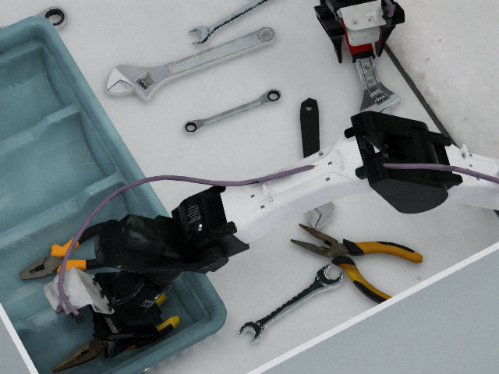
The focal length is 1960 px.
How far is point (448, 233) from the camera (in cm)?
256.6
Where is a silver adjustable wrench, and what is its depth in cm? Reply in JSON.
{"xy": [131, 82], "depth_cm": 264.8}
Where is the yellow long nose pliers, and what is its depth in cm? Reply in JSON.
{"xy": [376, 295], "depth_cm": 250.7}
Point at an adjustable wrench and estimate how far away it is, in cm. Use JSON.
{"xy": [307, 119], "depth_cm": 263.1}
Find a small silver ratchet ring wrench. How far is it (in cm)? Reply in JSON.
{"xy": [200, 122], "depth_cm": 263.0}
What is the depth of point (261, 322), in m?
2.50
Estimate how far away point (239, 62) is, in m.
2.68
